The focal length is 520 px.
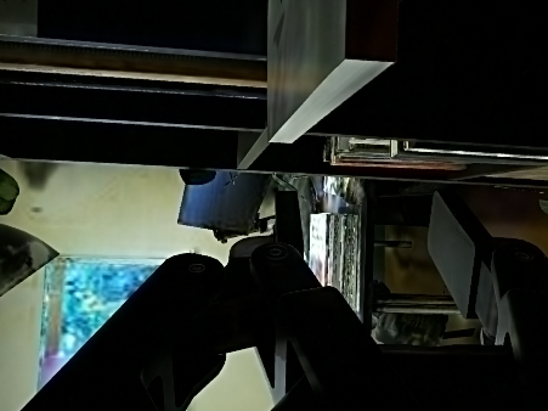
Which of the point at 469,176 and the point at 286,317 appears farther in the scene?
the point at 469,176

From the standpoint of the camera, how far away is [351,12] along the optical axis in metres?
0.15

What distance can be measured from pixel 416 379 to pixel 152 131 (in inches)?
29.87

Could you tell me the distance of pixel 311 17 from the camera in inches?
7.73

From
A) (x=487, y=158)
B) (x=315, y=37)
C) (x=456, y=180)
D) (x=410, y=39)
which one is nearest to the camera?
(x=315, y=37)

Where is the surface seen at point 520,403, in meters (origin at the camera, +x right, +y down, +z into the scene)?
(0.039, 0.031, 0.086)

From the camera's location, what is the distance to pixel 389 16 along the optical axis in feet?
0.49

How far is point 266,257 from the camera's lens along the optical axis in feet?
0.39

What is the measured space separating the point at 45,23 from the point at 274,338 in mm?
299

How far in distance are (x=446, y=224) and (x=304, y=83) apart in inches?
3.39

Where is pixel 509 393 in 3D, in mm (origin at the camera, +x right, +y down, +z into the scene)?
(38, 30, 87)

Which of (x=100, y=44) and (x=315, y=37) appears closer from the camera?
(x=315, y=37)

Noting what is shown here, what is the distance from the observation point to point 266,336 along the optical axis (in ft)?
0.41

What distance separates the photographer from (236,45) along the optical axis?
1.162 ft

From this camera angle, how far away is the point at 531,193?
1831 millimetres

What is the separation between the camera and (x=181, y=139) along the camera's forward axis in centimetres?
81.0

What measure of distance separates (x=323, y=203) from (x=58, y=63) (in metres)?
1.49

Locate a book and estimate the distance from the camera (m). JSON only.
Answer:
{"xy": [453, 167], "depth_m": 0.802}
